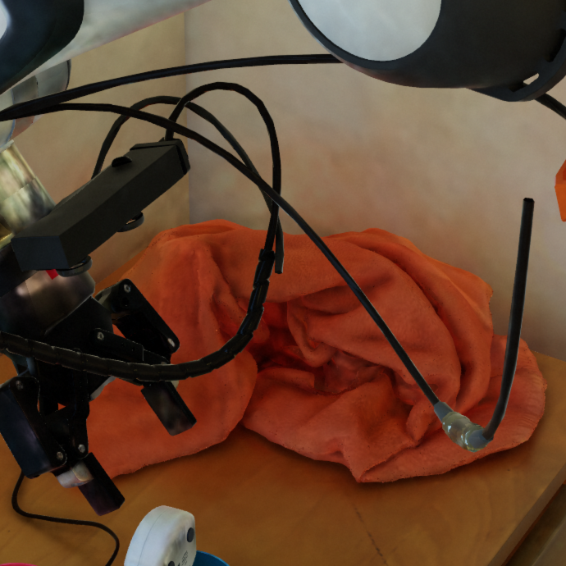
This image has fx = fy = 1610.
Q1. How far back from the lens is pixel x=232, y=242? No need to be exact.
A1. Approx. 4 feet

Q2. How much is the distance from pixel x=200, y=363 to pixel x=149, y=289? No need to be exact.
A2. Approx. 1 foot

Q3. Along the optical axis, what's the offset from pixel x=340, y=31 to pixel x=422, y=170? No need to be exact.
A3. Approx. 3 feet

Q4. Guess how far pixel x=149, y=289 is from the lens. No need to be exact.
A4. Approx. 4 feet

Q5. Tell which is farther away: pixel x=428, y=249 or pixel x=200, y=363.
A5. Pixel x=428, y=249

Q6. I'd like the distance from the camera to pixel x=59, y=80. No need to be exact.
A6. Approx. 3 feet

